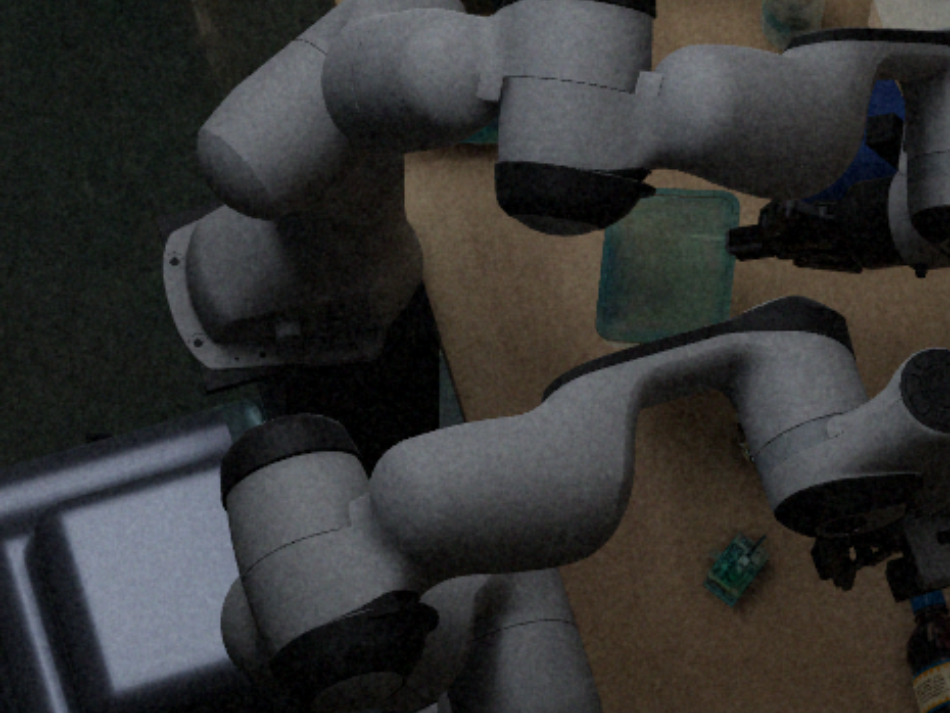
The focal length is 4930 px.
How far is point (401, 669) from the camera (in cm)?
344.2
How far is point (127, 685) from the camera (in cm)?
406.8
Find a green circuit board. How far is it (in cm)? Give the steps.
Location: (730, 564)
Edges: (711, 592), (751, 541)
Size in the image = √((751 − 711)² + (592 − 541)²) = 65 px
True size ≈ 5.5 cm
Depth = focal length × true size ÷ size in the image = 4930 × 5.5 ÷ 65 = 417.2 cm
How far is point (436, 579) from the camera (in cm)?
345.7
